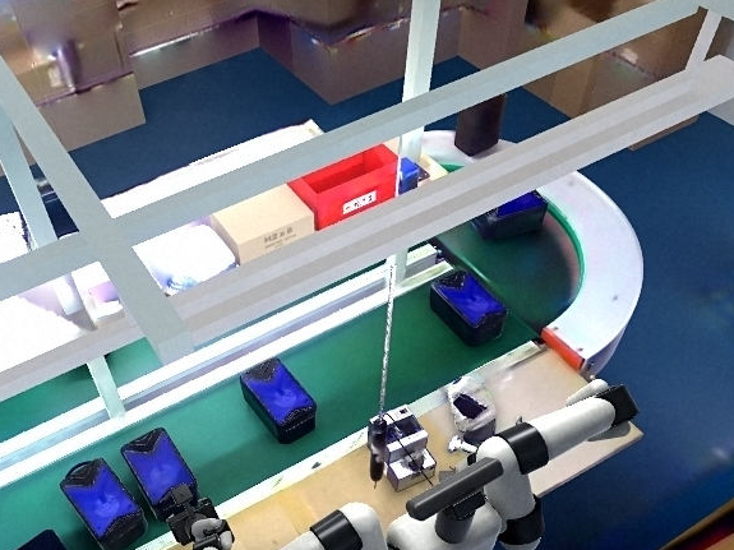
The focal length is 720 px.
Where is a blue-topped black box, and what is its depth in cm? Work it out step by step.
Position in the image: (102, 517)
Opposite edges: (82, 520), (126, 488)
Size in the image = √((126 − 82)² + (520 − 488)²) = 54 px
True size ≈ 13.9 cm
Depth = focal length × true size / size in the image = 720 × 13.9 / 54 = 185.3 cm
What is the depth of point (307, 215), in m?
1.866
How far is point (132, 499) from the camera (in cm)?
189.7
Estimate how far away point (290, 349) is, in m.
2.318
